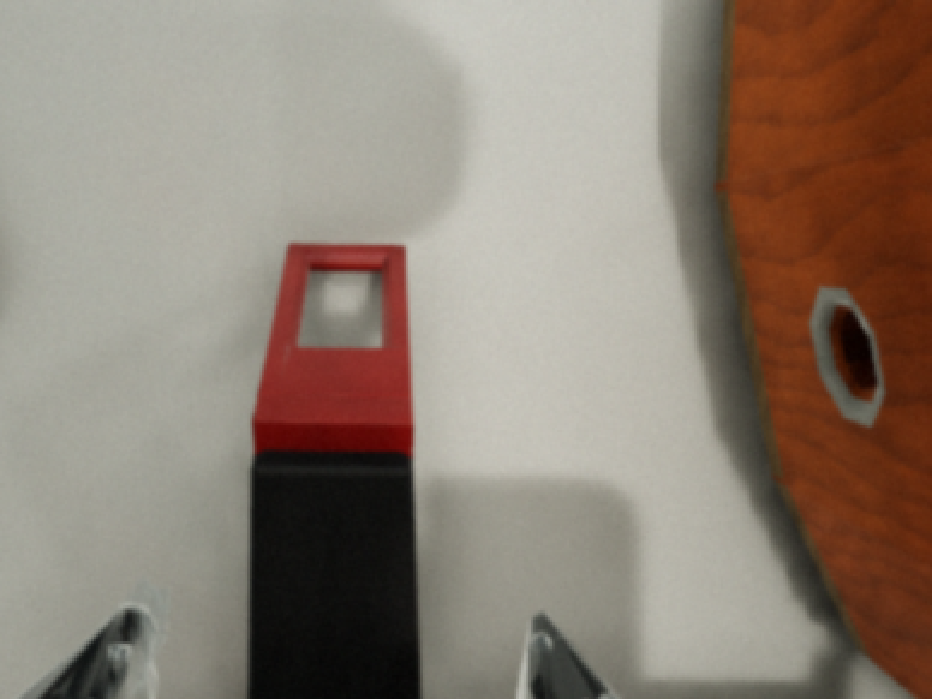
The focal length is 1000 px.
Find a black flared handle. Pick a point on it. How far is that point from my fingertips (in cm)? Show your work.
Where the fingertips would meet: pixel (336, 651), depth ≈ 10.3 cm
Black flared handle: pixel (320, 522), depth ≈ 10.1 cm
Forward = object depth - fingertip depth = 10.1 - 10.3 = -0.2 cm
Right of the fingertips ≈ -0.1 cm
Down from the fingertips ≈ -1.4 cm
Distance = √(forward² + right² + down²) = √((-0.2)² + (-0.1)² + (-1.4)²) = 1.4 cm
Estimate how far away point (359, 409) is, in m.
0.100
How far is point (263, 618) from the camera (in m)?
0.108
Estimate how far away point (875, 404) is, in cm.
10.3
